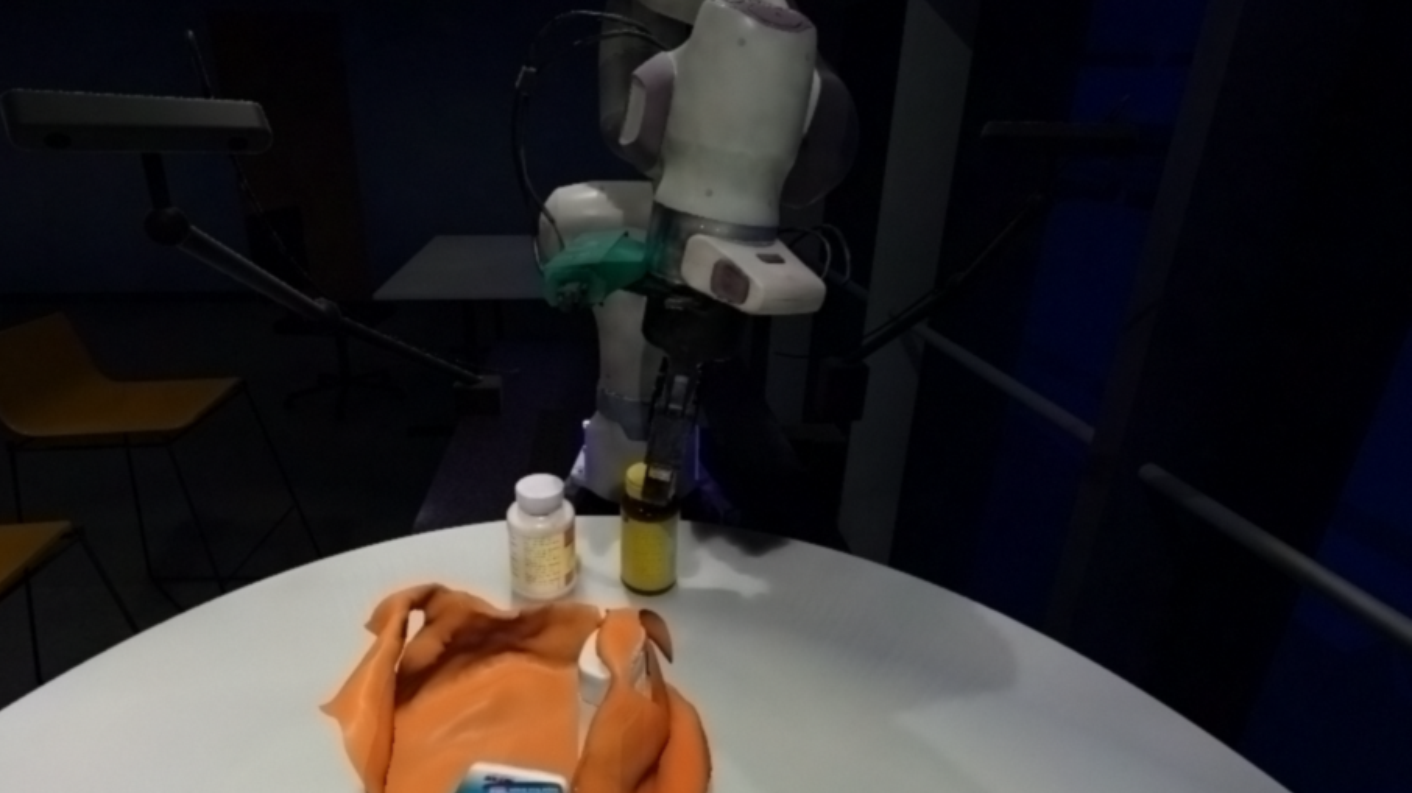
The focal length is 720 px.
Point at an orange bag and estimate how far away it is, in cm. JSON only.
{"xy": [463, 711], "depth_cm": 47.7}
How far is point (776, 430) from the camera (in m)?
1.227
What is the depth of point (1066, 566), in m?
1.281
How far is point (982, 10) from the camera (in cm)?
181.2
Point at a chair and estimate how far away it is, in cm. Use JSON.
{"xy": [41, 376], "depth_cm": 186.5}
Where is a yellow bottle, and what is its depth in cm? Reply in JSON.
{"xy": [644, 550], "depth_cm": 58.7}
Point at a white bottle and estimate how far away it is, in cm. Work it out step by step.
Location: (540, 560)
Edges: (508, 551), (574, 549)
Size in the image = √((574 − 508)² + (551 − 549)²) = 66 px
Real size ≈ 5.5 cm
Depth = focal length × real size ÷ size in the image = 720 × 5.5 ÷ 66 = 60.0 cm
